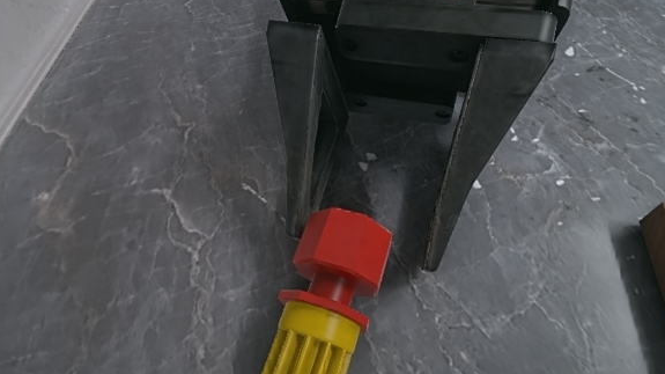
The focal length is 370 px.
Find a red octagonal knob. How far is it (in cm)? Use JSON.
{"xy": [313, 329], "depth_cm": 11.6}
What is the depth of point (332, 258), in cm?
12.3
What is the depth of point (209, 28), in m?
0.268
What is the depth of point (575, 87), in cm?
20.6
